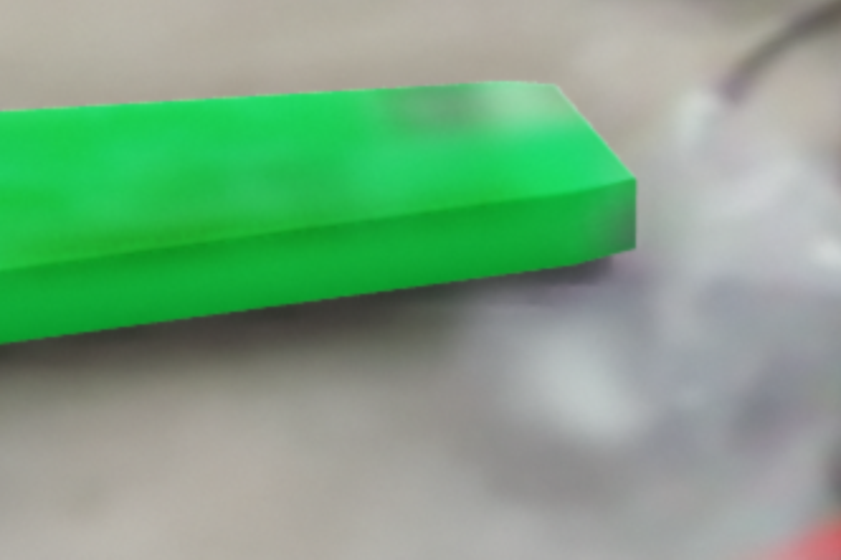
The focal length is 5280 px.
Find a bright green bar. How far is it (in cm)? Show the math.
Position in the image: (305, 186)
Opposite edges: (34, 109), (65, 334)
Size in pixels = √((65 - 34)² + (334 - 109)²) = 227 px
Real size ≈ 2.1 cm
Distance = focal length · real size / size in pixels = 5280 · 2.1 / 227 = 48.8 cm
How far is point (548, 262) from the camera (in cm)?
49.2
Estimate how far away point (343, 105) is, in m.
0.493
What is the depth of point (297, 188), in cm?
48.6
